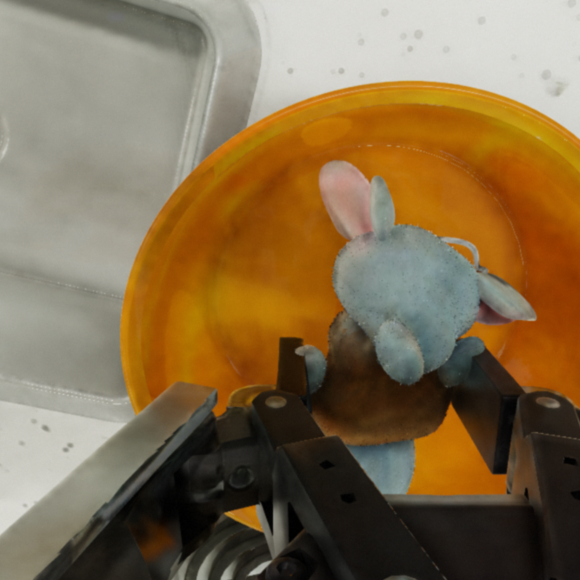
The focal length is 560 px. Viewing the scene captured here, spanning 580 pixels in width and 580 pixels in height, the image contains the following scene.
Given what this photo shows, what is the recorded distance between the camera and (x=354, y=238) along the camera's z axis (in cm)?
15.3

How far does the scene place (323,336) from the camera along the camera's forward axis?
0.214 meters

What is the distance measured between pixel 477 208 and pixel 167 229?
0.108 meters

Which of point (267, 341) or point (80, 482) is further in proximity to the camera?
point (267, 341)

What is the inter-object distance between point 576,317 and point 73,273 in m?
0.233

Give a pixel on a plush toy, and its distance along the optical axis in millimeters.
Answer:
(385,362), 126 millimeters

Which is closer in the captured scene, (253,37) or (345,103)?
(345,103)

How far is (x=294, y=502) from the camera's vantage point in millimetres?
95

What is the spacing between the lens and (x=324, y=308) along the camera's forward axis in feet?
0.685

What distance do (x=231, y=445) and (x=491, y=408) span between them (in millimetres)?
64

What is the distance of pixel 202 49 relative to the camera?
24.8 cm

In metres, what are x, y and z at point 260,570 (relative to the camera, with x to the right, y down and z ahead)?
(-0.015, 0.141, 0.287)

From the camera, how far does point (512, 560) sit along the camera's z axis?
8.1 cm

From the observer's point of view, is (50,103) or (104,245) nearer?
(50,103)

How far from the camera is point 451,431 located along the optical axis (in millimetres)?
222

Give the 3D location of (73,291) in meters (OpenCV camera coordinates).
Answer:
(-0.112, 0.001, 0.293)

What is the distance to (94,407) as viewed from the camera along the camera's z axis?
24.8cm

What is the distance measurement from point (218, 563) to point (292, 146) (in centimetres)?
19.9
